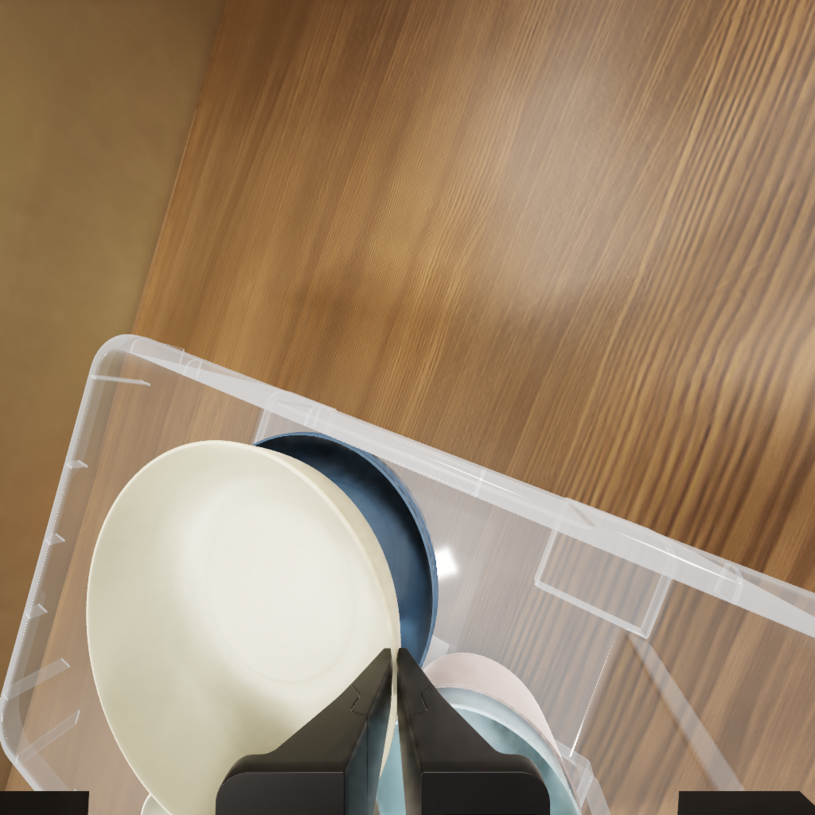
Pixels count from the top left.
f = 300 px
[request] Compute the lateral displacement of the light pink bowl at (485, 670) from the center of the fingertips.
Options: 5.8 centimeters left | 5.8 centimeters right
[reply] 5.8 centimeters right
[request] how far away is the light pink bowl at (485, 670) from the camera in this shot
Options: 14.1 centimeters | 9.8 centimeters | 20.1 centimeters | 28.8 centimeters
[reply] 20.1 centimeters
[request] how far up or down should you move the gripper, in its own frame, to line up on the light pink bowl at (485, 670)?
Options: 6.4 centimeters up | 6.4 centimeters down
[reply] 6.4 centimeters down
